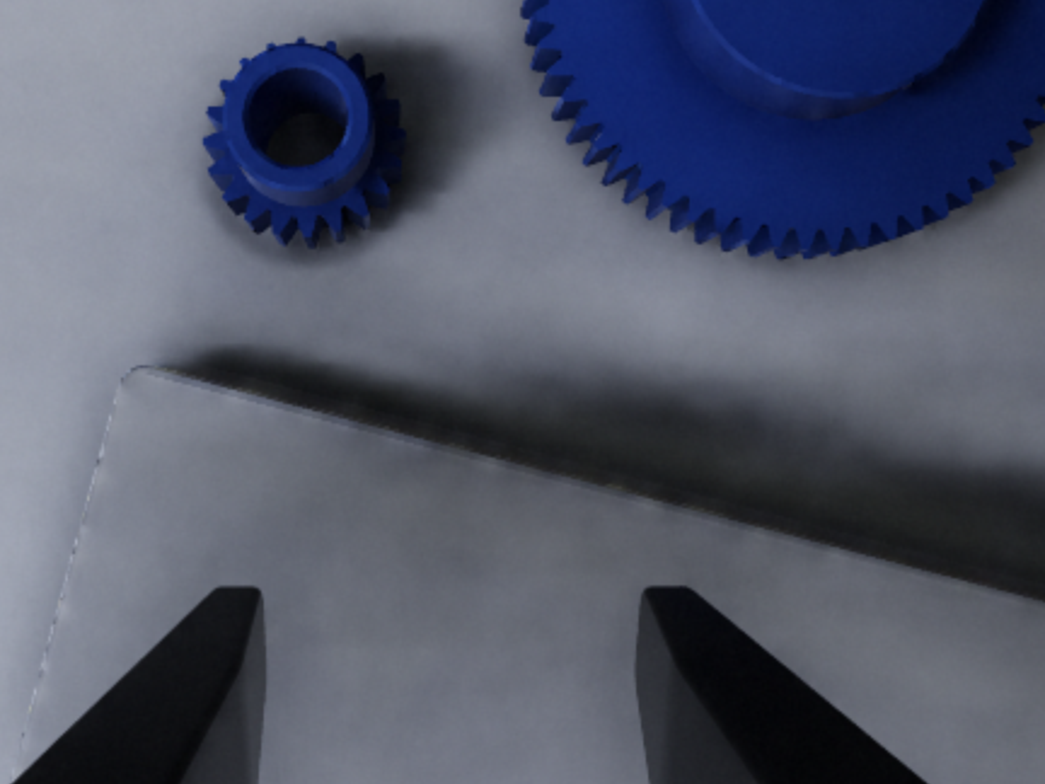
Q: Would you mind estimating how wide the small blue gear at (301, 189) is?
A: The breadth of the small blue gear at (301, 189) is about 2.3 cm.
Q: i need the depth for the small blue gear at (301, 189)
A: From where the picture was taken, the small blue gear at (301, 189) is about 13.7 cm away.
